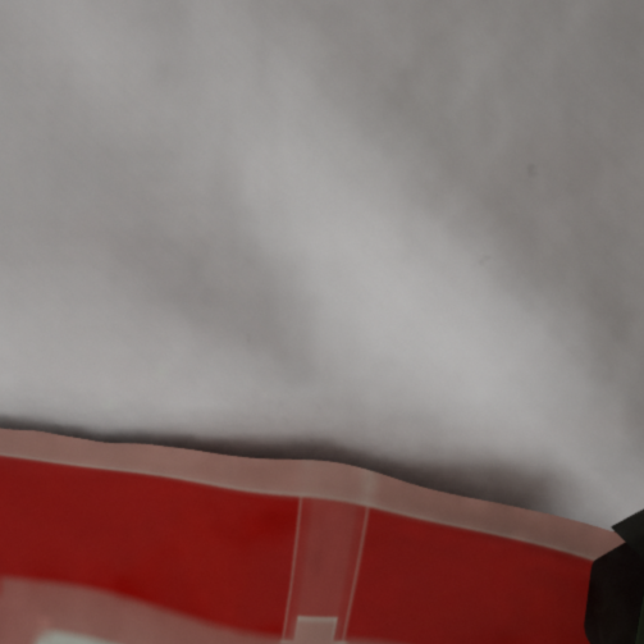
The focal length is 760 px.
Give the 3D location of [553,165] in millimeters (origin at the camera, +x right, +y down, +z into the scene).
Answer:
(56, -38, 187)

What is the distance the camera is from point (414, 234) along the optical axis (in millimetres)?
188

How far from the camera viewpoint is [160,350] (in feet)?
0.625

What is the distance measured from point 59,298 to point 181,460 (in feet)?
0.166

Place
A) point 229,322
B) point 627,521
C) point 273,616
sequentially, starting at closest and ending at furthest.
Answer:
point 627,521 < point 273,616 < point 229,322

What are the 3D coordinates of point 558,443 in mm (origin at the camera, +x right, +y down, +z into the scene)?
(62, 32, 199)

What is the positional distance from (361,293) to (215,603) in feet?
0.267

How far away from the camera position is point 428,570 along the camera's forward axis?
0.171 m

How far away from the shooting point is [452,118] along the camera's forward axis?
0.184m

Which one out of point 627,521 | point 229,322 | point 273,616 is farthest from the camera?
point 229,322

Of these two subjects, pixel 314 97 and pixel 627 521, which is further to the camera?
pixel 314 97

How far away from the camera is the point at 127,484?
0.180 meters

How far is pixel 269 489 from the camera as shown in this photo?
18.4 cm

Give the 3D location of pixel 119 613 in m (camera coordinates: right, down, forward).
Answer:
(-0.045, 0.065, 0.165)

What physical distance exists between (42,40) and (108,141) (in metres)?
0.027

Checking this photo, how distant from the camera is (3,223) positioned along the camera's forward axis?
7.24 inches

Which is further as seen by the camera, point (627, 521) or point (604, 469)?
point (604, 469)

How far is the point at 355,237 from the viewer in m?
0.188

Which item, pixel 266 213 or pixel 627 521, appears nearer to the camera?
pixel 627 521

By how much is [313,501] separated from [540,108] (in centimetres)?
10.9

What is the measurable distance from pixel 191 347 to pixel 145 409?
0.020 meters

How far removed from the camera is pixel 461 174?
0.186 meters
